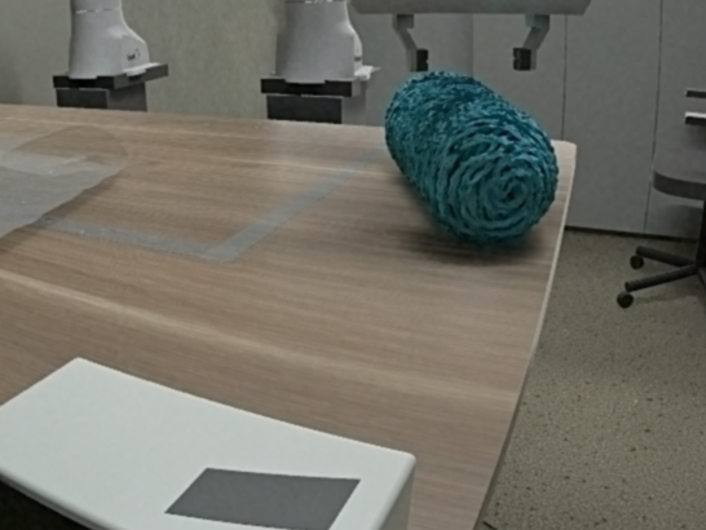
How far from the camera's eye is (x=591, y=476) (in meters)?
1.480

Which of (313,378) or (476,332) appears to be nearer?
(313,378)

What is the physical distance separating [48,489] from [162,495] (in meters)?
0.035

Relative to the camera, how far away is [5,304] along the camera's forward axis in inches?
15.02

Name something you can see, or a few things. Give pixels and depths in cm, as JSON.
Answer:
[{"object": "blue yarn", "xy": [476, 199], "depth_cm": 45.5}]

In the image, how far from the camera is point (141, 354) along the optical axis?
34.0cm

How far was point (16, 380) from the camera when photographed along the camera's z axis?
306 millimetres

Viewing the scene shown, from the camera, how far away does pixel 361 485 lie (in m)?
0.198

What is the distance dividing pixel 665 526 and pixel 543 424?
0.448m

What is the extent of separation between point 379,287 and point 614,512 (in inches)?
48.01

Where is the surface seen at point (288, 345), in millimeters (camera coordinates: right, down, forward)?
(-33, 43, 357)

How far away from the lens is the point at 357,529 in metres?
0.180

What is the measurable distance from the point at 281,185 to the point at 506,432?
1.297 ft

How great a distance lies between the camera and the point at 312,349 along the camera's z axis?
35.3 centimetres

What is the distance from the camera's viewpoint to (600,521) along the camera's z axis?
1.341 meters

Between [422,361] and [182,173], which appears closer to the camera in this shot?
[422,361]

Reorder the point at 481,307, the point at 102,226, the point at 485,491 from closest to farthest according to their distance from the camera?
1. the point at 485,491
2. the point at 481,307
3. the point at 102,226

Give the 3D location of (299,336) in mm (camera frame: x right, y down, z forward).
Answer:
(-28, 39, 366)
